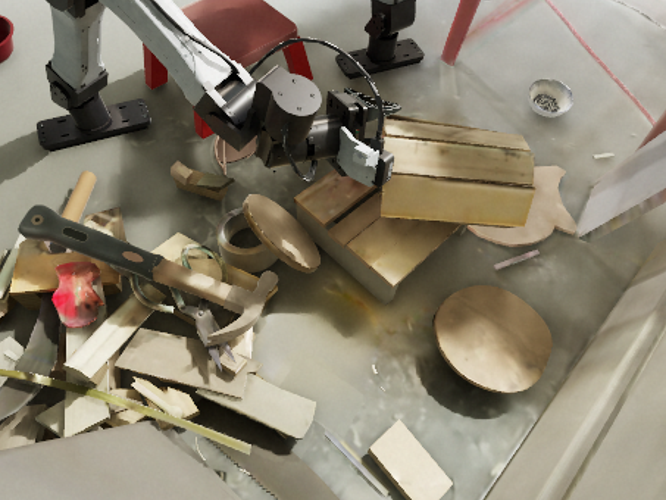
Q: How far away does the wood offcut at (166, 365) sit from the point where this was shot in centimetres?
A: approx. 64 centimeters
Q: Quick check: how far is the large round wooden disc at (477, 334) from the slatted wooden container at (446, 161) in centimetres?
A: approx. 26 centimeters
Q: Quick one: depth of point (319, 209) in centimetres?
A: approx. 74 centimeters
